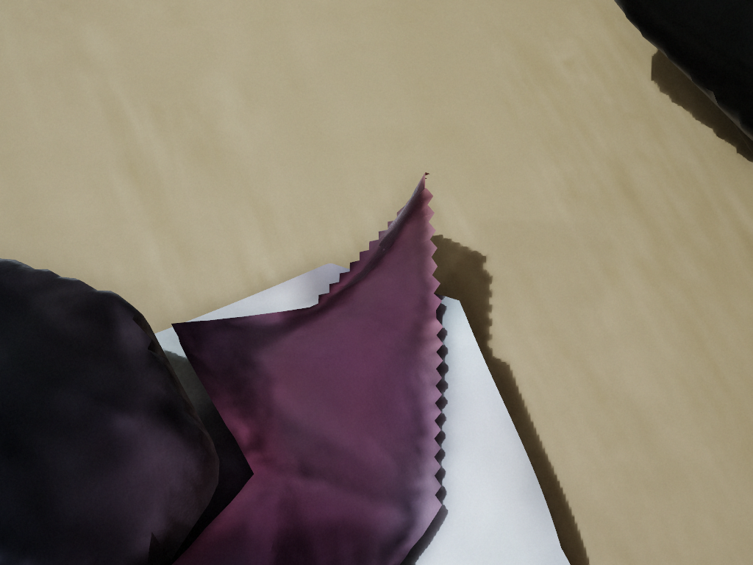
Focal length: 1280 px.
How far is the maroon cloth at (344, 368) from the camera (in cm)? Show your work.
Physical span ≈ 5.2 cm
Endpoints: (193, 369), (436, 368)
Span in the image = √((436 - 193)² + (369 - 368)²) = 243 px
Depth = focal length · physical span / span in the image = 1280 · 5.2 / 243 = 27.4 cm
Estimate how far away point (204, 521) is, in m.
0.267
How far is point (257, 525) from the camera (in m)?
0.247
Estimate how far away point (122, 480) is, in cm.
24.1
